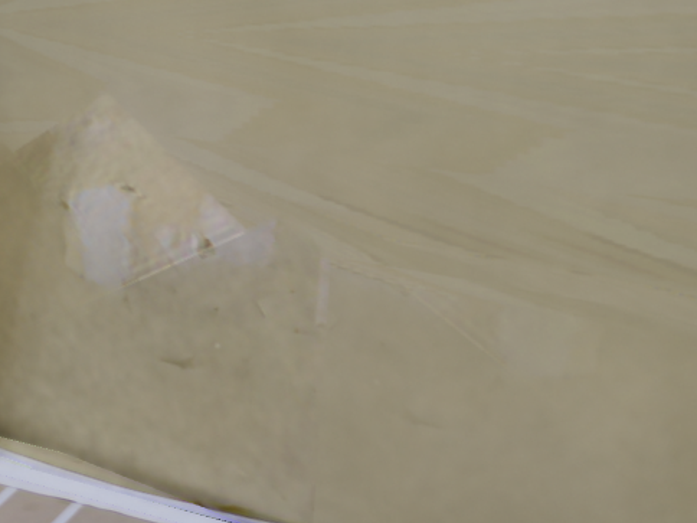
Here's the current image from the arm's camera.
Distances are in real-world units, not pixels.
Query: what is distance between the point at (12, 490) and the point at (101, 480)
Result: About 0.060 m
Query: What's the camera's distance to the point at (74, 506)?
Result: About 0.546 m
Query: Please tell me the depth of the point at (101, 480) as seen from the camera.
Result: About 0.581 m
Query: Depth reading at the point at (16, 451)?
Result: About 0.600 m
Query: I'd like to know the distance between the point at (16, 451) and the point at (74, 506).
Result: About 0.084 m
Query: Give me the range from the camera to the point at (12, 490).
Result: About 0.555 m
